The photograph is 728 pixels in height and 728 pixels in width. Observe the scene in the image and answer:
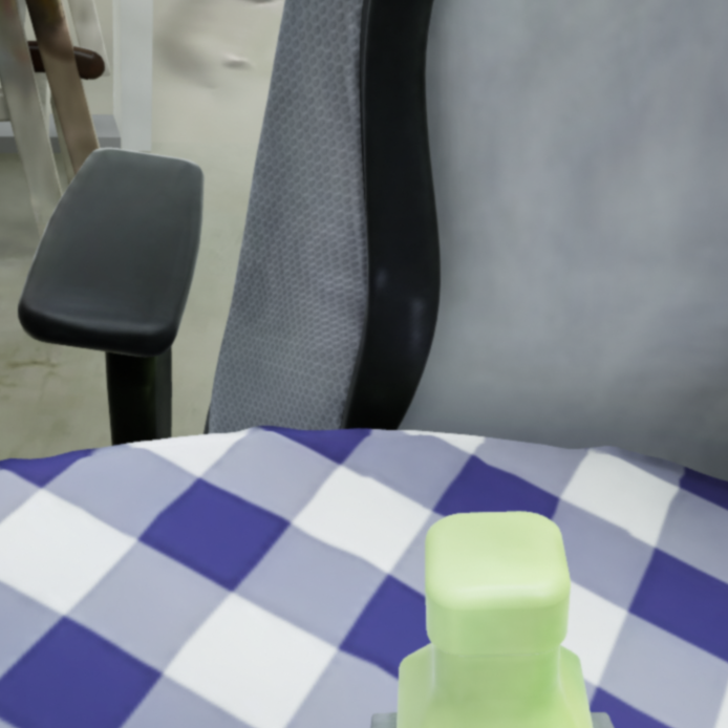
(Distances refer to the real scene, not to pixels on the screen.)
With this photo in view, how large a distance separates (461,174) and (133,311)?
0.270 metres

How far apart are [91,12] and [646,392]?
1611 mm

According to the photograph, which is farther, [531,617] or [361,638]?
[361,638]

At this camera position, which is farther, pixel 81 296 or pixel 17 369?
pixel 17 369

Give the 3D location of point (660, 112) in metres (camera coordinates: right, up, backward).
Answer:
(0.110, 0.093, -0.364)

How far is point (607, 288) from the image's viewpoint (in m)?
0.437

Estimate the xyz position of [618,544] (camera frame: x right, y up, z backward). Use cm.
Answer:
(10.7, -7.6, -40.5)

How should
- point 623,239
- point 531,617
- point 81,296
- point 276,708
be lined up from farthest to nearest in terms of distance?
point 81,296 → point 623,239 → point 276,708 → point 531,617

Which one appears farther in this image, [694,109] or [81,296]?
[81,296]

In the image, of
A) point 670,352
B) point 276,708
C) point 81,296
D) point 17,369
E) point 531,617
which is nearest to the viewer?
point 531,617

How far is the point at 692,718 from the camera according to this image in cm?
34.3

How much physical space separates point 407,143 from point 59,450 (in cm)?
115.5

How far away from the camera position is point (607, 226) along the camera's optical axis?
0.410m

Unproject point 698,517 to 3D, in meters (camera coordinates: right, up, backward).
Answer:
(0.148, -0.068, -0.425)

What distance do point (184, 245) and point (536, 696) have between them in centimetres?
56.5

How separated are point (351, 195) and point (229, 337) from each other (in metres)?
0.132

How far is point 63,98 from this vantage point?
1.395m

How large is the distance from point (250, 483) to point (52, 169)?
1131 millimetres

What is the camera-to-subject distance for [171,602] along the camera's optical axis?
35.0cm

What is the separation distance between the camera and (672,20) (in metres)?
0.333

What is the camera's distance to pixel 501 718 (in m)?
0.138

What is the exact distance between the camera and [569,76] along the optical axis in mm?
357

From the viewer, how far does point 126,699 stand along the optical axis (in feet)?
1.046
